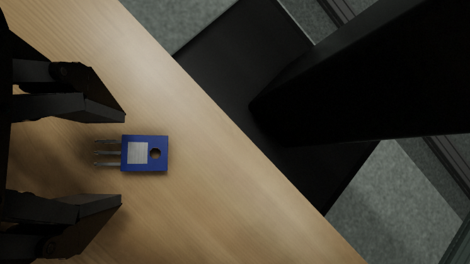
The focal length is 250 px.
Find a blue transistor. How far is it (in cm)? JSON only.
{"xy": [134, 162], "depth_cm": 18.1}
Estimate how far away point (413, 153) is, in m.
1.056
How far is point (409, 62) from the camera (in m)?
0.250
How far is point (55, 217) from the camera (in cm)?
10.1
